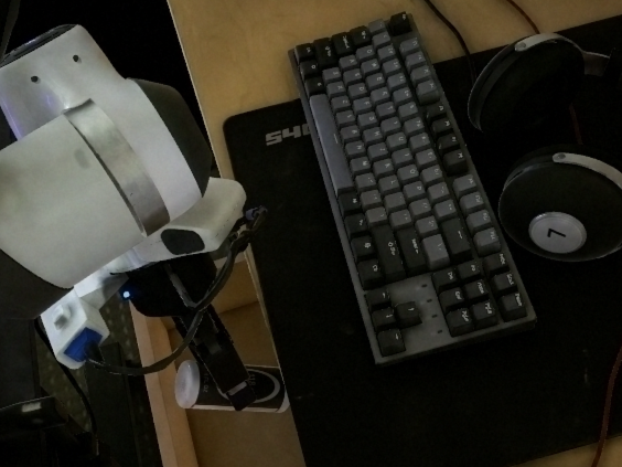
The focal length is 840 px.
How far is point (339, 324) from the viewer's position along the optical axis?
2.324ft

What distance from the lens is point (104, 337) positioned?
0.608 m

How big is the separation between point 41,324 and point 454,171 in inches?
43.94

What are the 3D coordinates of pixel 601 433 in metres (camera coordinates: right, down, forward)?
(0.219, 0.150, 0.634)

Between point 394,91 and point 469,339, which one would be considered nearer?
point 469,339

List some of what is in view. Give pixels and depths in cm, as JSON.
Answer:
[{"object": "black cable", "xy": [456, 33], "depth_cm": 86.4}, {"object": "black headphones", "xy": [561, 220], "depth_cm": 65.6}, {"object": "red cable", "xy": [606, 421], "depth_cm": 63.7}]

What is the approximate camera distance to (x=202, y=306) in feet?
1.879

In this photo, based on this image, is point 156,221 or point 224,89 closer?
point 156,221

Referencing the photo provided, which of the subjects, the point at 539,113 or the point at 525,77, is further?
the point at 539,113

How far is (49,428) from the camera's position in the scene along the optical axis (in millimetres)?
719

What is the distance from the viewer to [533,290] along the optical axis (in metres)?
0.705

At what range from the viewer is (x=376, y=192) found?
2.426ft

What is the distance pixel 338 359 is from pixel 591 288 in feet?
0.720

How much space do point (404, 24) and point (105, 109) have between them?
0.409 meters

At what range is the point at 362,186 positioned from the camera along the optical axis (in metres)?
0.744

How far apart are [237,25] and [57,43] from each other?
381 millimetres

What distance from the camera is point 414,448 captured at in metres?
0.646

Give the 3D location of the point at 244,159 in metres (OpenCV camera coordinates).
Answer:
(-0.065, -0.071, 0.811)
